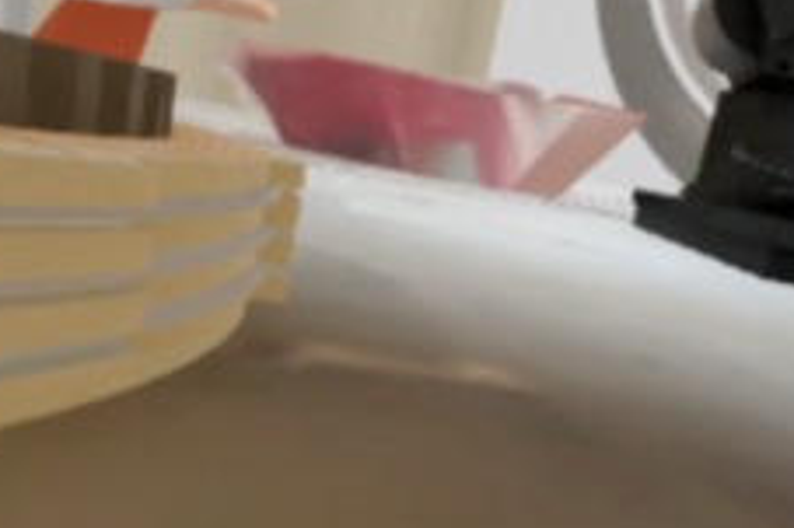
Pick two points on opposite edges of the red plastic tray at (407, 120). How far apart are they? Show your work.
Real size ≈ 29.8 cm
Opposite edges: (245, 92), (608, 152)
Size in the image = √((608 - 245)² + (152 - 92)²) = 368 px
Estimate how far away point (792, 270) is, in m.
0.28
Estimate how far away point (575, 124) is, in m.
0.53
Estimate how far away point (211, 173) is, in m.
0.06
